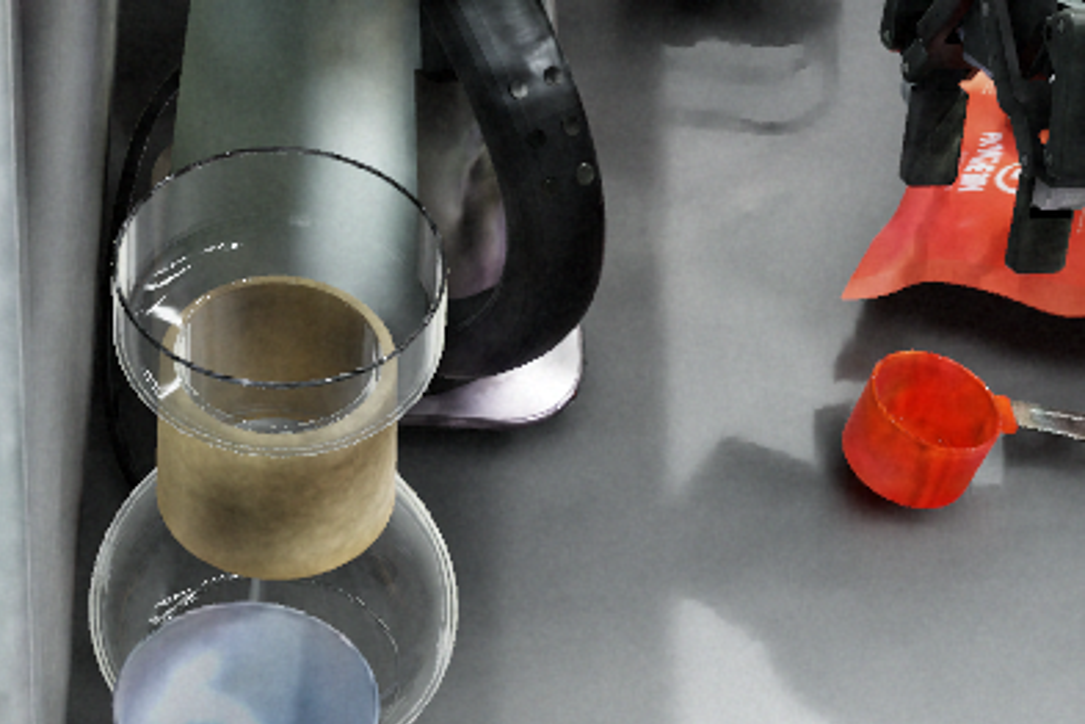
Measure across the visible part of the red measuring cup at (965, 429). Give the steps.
Physical size ~ 5.2 cm
Edge pixels: (934, 507), (984, 384)
Size in the image = sqrt((984 - 934)**2 + (507 - 384)**2) = 133 px
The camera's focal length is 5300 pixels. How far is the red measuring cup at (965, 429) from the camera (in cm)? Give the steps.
Distance = focal length * physical size / size in the image = 5300 * 5.2 / 133 = 207.2 cm
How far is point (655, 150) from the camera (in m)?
2.121
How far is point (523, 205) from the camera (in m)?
1.858
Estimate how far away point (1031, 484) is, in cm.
200.4
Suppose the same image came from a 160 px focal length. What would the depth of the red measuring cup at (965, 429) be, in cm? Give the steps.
Distance = focal length * physical size / size in the image = 160 * 5.2 / 133 = 6.3 cm
